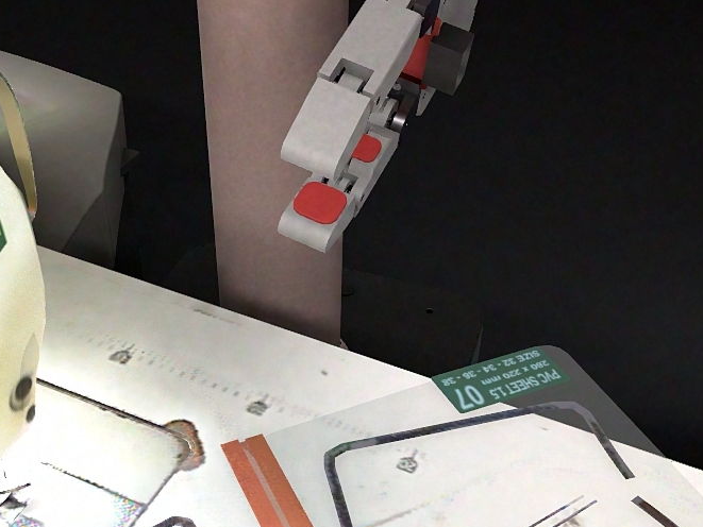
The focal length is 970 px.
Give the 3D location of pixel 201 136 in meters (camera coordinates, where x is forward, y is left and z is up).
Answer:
(2.329, 0.361, 0.305)

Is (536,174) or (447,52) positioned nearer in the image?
(447,52)

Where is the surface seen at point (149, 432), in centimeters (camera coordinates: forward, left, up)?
(58.0, 12.2, -10.2)

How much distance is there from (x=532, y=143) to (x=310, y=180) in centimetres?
178.1

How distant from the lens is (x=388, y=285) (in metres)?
1.483

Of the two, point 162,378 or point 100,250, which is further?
point 100,250

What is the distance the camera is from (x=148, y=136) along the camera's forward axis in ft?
7.620

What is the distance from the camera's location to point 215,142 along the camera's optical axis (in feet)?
3.480

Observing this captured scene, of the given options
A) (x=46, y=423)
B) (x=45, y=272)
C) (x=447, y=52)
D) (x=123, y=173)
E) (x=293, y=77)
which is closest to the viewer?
(x=46, y=423)

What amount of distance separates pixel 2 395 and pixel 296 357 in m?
0.219

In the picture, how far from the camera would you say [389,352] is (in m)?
1.362

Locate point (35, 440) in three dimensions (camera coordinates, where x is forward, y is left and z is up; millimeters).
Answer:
(573, 188, -105)

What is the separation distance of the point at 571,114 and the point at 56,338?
79.61 inches

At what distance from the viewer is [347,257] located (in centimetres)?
195.8

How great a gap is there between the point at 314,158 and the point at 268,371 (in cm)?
15.2

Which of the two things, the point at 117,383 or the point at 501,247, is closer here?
the point at 117,383

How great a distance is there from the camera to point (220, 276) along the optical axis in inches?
46.77

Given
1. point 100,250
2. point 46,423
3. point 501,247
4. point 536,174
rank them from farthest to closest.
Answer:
1. point 536,174
2. point 501,247
3. point 100,250
4. point 46,423

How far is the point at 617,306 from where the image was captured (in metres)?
1.856

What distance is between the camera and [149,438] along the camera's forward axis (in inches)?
22.69

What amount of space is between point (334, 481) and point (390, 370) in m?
0.102

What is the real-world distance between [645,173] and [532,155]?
0.862 ft

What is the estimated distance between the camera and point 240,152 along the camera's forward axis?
1.038 meters
